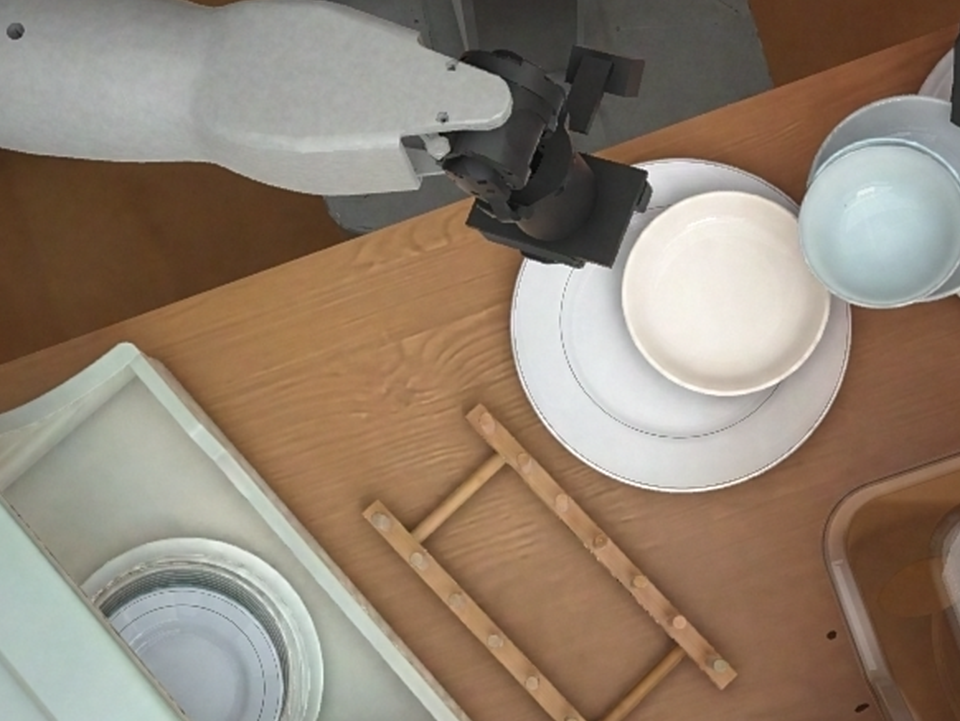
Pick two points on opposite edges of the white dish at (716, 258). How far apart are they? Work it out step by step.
Real size ~ 15.1 cm
Edge pixels: (680, 201), (764, 389)
Size in pixels = sqrt((764 - 680)**2 + (389 - 201)**2) = 206 px
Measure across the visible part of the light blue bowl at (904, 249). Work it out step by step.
Real size ~ 11.6 cm
Edge pixels: (884, 143), (884, 308)
Size in pixels = 308 - 143 = 165 px
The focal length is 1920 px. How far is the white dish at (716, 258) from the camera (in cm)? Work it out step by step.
Depth = focal length * real size / size in pixels = 1920 * 15.1 / 206 = 140.7 cm
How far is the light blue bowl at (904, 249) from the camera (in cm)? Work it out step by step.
Depth = focal length * real size / size in pixels = 1920 * 11.6 / 165 = 135.0 cm
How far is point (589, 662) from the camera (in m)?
1.40
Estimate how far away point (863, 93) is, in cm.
146.2
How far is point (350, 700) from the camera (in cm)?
139.4
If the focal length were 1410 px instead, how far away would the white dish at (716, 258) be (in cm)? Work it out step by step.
Depth = focal length * real size / size in pixels = 1410 * 15.1 / 206 = 103.4 cm
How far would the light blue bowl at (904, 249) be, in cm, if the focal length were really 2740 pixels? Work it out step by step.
Depth = focal length * real size / size in pixels = 2740 * 11.6 / 165 = 192.6 cm
